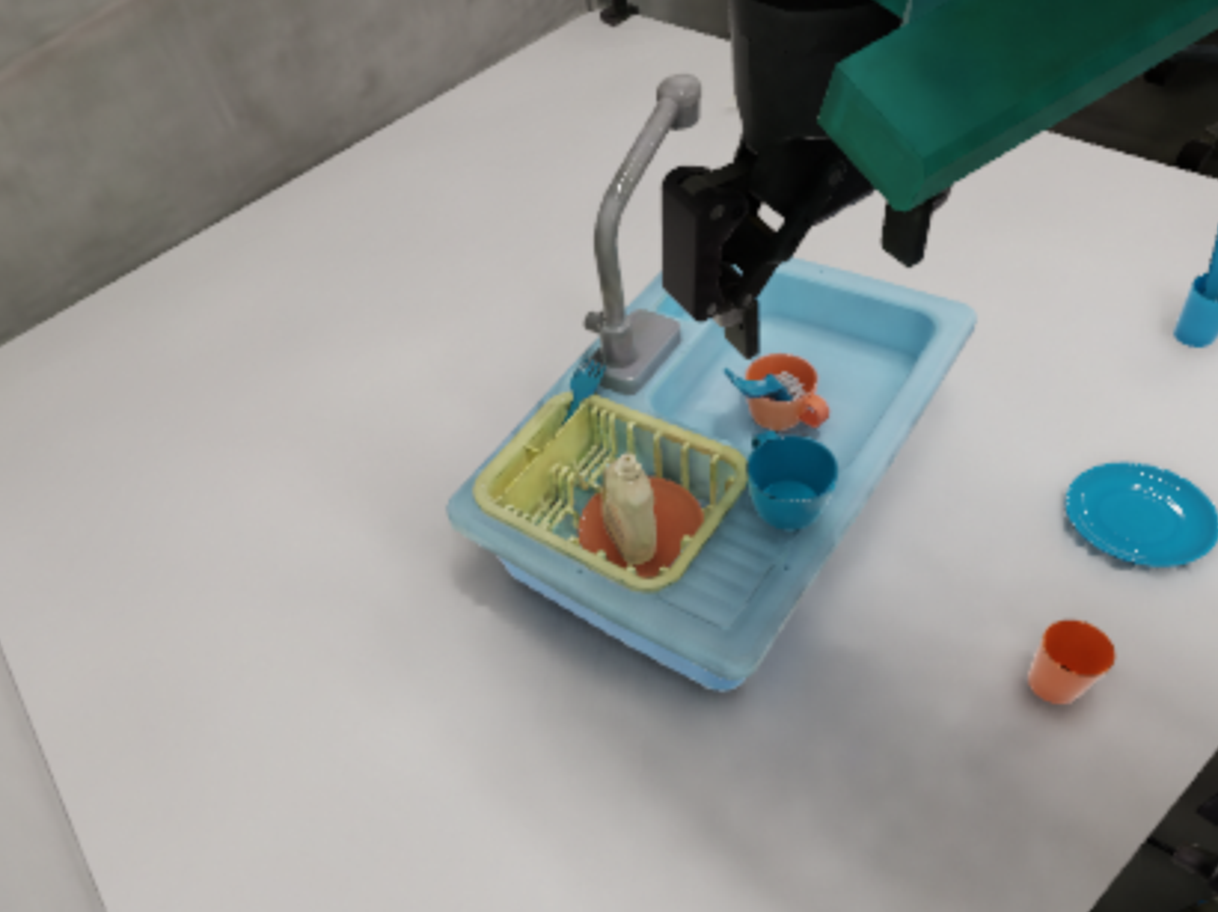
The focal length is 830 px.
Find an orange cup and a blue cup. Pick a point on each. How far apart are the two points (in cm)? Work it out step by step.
Orange cup: at (1076, 643), depth ≈ 55.6 cm
Blue cup: at (788, 482), depth ≈ 59.1 cm
Difference in the image plane ≈ 21.2 cm
Depth difference = 59.1 - 55.6 = 3.5 cm
Distance = √(difference in the image plane² + depth difference²) = √(21.2² + 3.5²) = 21.5 cm
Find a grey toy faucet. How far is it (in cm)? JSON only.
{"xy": [628, 352], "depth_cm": 67.0}
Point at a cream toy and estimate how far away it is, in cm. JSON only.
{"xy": [628, 515], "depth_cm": 59.4}
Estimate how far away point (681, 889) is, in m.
0.54
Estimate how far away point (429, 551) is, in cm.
75.0
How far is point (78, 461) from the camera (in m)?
0.92
